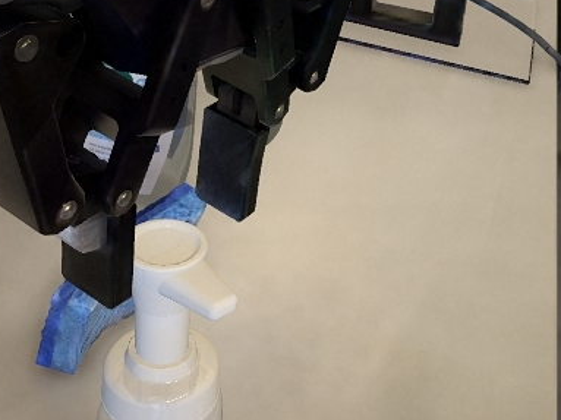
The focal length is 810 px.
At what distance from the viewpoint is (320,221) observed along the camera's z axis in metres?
0.587

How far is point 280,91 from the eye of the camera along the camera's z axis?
252 mm

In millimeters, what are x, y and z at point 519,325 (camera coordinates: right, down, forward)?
(155, 75, 516)

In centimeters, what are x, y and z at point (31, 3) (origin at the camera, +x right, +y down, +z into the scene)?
(-5.0, -4.2, 17.0)

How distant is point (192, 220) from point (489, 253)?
0.734 feet

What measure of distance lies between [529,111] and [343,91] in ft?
0.599

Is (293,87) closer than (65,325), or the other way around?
(293,87)

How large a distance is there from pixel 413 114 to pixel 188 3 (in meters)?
0.562

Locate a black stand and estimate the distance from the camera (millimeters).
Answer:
(366, 6), 862 millimeters

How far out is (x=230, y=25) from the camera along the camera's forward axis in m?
0.220

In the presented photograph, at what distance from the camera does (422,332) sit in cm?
50.3

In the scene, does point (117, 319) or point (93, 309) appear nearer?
point (93, 309)

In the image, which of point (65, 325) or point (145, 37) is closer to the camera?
point (145, 37)

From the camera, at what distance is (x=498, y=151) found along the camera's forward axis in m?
0.694

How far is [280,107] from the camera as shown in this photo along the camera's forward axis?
258 millimetres

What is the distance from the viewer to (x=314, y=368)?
47.3 cm

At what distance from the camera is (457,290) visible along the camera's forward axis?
539 millimetres
